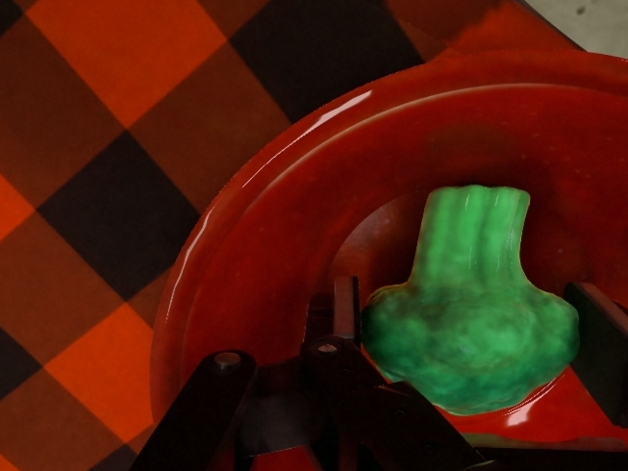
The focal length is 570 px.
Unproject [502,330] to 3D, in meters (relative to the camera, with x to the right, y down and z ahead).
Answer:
(0.044, 0.022, 0.131)

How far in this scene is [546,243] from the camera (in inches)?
6.81

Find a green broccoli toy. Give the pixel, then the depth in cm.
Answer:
[451, 325], 13.2 cm

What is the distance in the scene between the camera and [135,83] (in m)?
0.17

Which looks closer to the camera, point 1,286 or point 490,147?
point 490,147

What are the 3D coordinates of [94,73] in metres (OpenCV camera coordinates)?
(-0.062, -0.046, 0.165)

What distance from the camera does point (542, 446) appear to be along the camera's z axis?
94mm

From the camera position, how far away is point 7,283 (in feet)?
0.62

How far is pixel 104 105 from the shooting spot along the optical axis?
0.550 feet

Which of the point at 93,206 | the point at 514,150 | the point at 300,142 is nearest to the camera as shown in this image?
the point at 300,142

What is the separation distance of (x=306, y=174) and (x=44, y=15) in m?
0.09

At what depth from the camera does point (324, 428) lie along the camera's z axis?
12.0 centimetres

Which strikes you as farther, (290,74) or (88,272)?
(88,272)

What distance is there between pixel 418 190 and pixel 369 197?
15 millimetres

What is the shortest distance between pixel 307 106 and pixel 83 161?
69mm

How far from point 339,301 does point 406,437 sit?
0.192ft

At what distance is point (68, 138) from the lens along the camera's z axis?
0.17 metres

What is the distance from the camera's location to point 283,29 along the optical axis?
0.16 metres
